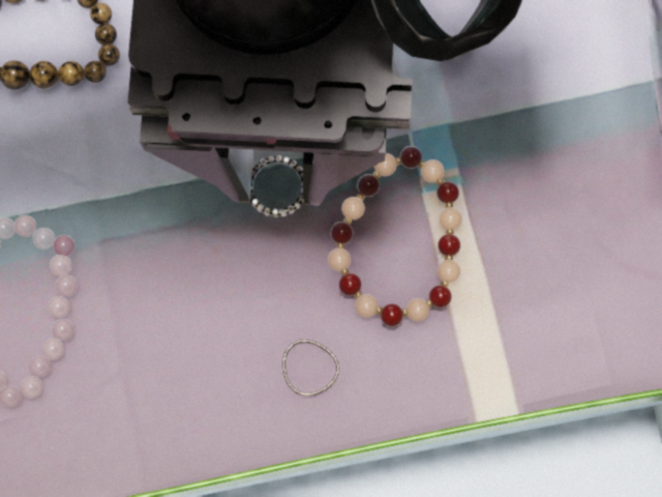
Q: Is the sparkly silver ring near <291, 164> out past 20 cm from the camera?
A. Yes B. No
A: A
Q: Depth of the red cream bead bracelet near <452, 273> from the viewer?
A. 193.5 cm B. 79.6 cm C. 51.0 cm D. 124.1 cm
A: C
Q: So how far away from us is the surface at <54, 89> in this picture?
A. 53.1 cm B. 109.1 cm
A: A
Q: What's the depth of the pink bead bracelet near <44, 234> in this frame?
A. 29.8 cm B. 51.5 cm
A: B
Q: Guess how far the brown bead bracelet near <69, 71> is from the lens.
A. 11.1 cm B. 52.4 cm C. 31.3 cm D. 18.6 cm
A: B
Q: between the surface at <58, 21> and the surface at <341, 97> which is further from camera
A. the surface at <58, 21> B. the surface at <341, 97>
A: A
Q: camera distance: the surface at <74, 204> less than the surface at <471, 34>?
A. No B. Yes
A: A
